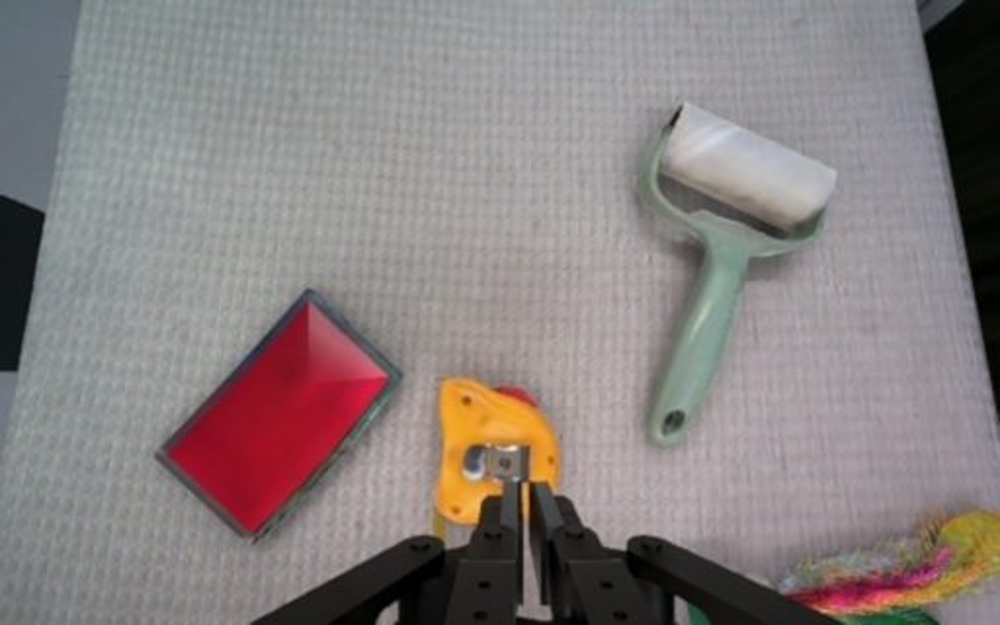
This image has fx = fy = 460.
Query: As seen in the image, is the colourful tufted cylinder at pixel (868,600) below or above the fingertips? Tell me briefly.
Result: In the image, the colourful tufted cylinder at pixel (868,600) is below the fingertips.
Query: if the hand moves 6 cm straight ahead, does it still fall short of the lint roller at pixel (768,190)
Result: Yes
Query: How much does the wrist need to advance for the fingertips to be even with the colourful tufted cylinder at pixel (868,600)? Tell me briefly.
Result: About 8.4 cm.
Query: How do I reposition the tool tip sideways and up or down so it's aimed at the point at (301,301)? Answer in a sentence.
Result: Shift 12.6 cm to the left and 7.6 cm up.
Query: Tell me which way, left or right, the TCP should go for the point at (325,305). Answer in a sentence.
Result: It's left for the point at (325,305).
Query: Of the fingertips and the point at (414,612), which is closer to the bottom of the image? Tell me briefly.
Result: The point at (414,612) is closer to the bottom edge than the fingertips.
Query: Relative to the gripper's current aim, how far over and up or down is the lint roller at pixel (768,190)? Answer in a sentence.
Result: It needs 14.9 cm to the right and 14.1 cm up.
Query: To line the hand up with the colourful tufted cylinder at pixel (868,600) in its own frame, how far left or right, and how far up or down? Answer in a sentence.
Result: The alignment correction needed for the colourful tufted cylinder at pixel (868,600) in the gripper frame is 18.5 cm to the right and 8.2 cm down.
